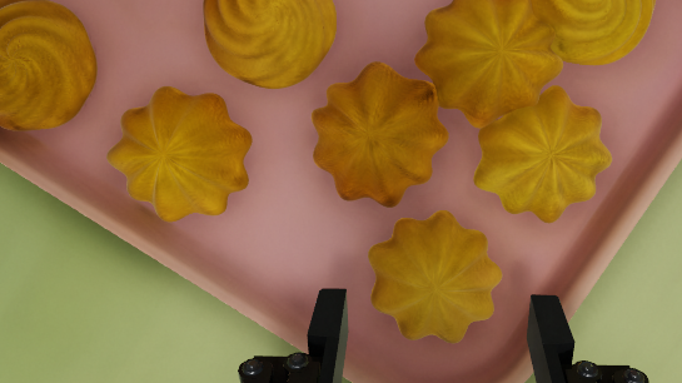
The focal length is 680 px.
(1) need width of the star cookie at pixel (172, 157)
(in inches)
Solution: Roughly 1.5 in.
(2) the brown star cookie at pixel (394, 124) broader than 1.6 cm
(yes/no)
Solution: yes
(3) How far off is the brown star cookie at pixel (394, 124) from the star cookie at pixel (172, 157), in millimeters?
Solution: Looks like 67 mm.
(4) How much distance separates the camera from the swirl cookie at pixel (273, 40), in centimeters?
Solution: Roughly 20.0 cm.
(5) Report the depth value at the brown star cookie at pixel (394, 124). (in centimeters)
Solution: About 20.1 cm.
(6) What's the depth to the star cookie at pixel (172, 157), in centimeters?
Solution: The depth is 20.1 cm.
